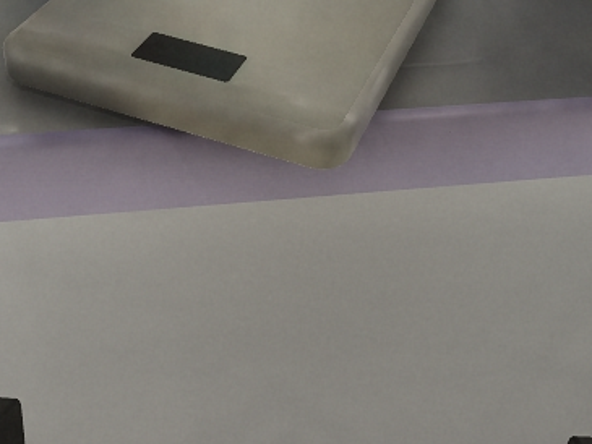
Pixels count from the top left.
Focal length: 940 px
900 millimetres: is the kitchen scale near (179, 47) farther than that from the camera?

no

distance from camera to the point at (367, 41)?

365 millimetres or so.

In this picture, how far from the camera is the point at (214, 5)?

378 millimetres from the camera.

How far is the point at (339, 51) from where the picture was taken?

Maybe 359 millimetres.

The point at (221, 72) — depth?

Its depth is about 344 millimetres.

In this picture, how far from the camera is the point at (124, 89)?

Roughly 339 millimetres.

Depth to the point at (70, 12), please.

Around 369 millimetres.

